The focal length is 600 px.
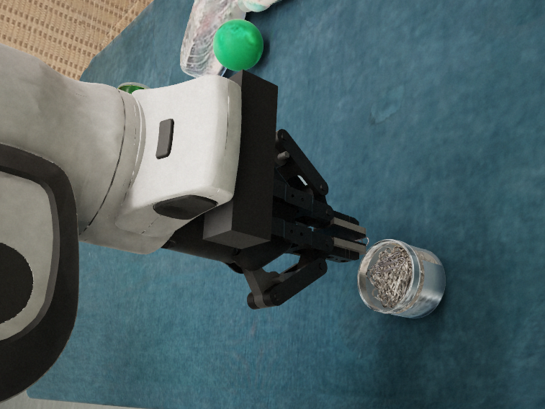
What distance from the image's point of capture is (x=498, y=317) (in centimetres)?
42.9

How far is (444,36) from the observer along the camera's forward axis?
53.3 centimetres

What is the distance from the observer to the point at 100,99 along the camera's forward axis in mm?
309

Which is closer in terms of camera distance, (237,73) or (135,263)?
(237,73)

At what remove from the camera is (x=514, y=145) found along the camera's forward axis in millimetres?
452

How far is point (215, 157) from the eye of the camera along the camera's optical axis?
285 mm

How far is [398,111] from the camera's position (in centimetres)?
55.5

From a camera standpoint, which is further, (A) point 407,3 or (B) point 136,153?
(A) point 407,3

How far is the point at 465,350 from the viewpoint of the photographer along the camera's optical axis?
44.3 centimetres

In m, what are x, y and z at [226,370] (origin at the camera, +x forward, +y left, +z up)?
(0.665, 0.051, -0.183)

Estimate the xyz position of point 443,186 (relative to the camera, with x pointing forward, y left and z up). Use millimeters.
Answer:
(495, -140, 14)

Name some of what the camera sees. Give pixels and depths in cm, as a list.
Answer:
- green ball [238, 47]: 72.8 cm

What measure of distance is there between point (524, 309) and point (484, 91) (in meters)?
0.178

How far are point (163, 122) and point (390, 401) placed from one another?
30.7 cm

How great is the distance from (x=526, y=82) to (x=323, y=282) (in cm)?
25.2

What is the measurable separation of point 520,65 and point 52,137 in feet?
1.163

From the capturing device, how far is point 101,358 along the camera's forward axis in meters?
0.919

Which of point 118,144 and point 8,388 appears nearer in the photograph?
point 8,388
